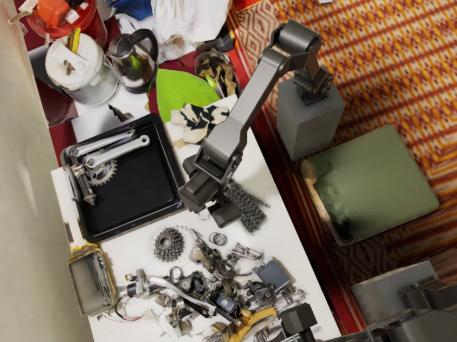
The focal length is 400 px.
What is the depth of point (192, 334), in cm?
101.0
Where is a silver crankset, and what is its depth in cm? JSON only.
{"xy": [104, 155], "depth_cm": 112.7}
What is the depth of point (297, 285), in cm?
100.2
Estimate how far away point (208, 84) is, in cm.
147.6
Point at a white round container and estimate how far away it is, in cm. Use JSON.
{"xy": [98, 71], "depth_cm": 144.1}
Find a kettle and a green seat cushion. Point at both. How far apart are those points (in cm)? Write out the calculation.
Kettle: pixel (127, 48), depth: about 141.5 cm
Green seat cushion: pixel (375, 198), depth: about 124.7 cm
Gap across the image: about 97.3 cm
Depth gap = 141.5 - 124.7 = 16.8 cm
Total distance = sqrt(gap across the image^2 + depth gap^2) = sqrt(97.3^2 + 16.8^2) = 98.7 cm
